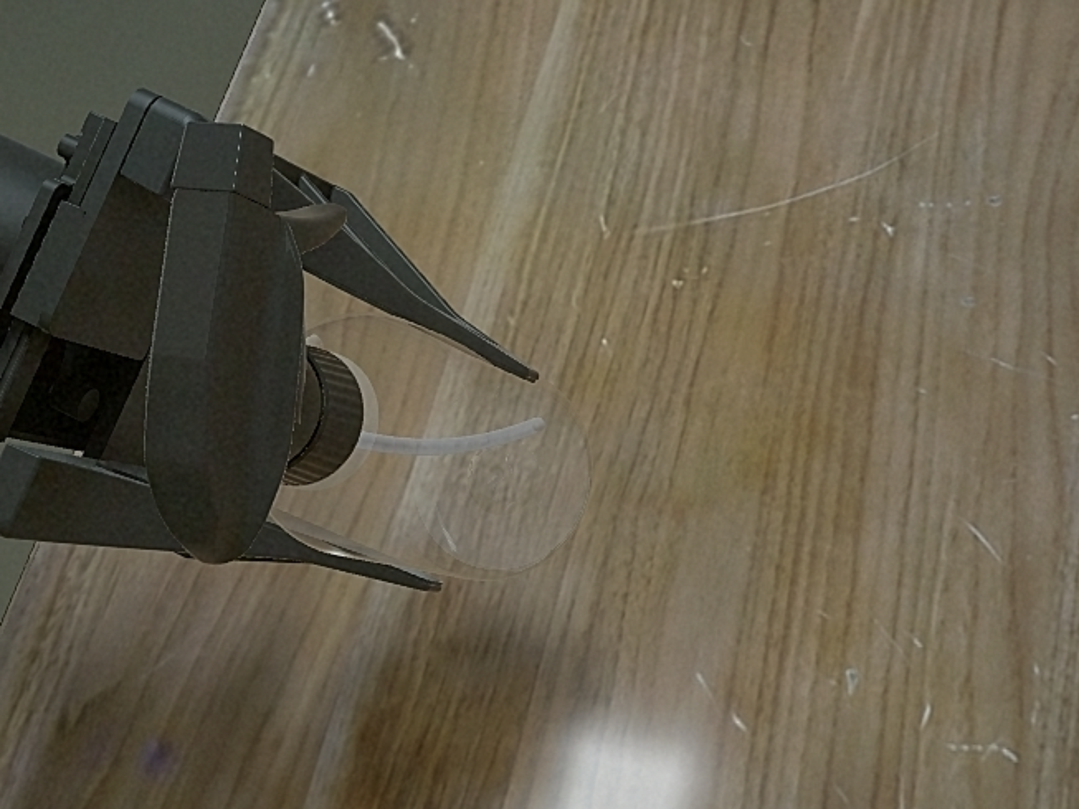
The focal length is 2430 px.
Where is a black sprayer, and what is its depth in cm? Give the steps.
Location: (223, 316)
Edges: (245, 552), (271, 138)
Size in pixels = √((271 − 245)² + (552 − 138)²) = 415 px
Real size ≈ 8.9 cm
Depth = focal length × real size / size in pixels = 2430 × 8.9 / 415 = 52.1 cm
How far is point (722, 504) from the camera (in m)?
0.743
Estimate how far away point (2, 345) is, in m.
0.568
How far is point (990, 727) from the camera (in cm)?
69.4
